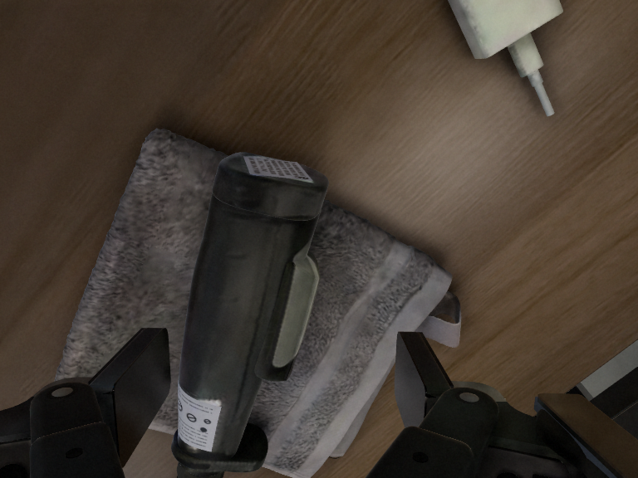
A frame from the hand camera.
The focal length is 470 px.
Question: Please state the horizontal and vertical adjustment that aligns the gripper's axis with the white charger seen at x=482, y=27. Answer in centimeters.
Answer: right by 8.3 / up by 11.7

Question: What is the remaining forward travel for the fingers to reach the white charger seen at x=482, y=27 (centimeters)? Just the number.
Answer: 7.7

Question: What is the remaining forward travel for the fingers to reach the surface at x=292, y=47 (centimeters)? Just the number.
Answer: 9.8

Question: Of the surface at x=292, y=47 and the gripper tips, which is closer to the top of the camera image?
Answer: the surface at x=292, y=47

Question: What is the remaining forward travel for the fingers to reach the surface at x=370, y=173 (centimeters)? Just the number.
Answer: 10.9

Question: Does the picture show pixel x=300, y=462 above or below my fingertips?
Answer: below

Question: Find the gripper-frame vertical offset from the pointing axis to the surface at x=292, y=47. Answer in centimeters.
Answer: up by 11.3

